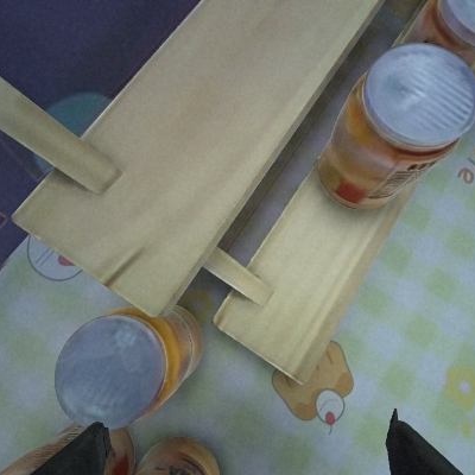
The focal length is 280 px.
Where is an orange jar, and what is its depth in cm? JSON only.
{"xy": [362, 162], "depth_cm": 15.7}
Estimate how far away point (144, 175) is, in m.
0.125
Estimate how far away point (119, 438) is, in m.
0.206
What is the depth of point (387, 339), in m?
0.240
